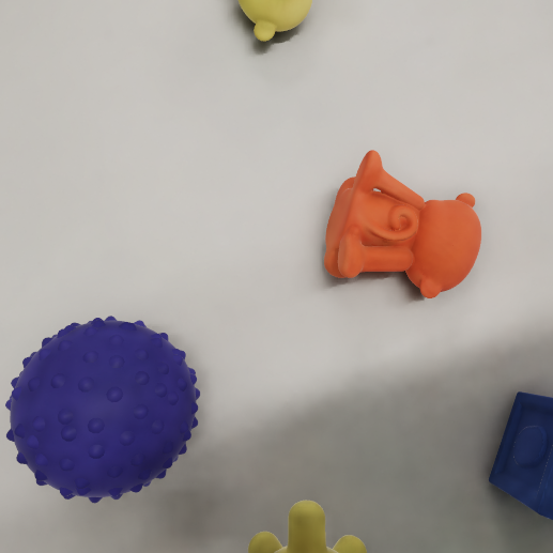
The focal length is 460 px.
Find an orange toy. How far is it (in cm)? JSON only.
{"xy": [396, 212], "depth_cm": 23.7}
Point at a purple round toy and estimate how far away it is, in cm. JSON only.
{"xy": [103, 433], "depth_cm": 18.4}
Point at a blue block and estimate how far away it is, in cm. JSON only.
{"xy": [537, 449], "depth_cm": 22.7}
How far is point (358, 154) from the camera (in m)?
0.28
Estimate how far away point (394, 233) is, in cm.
23.7
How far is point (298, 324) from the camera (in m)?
0.27
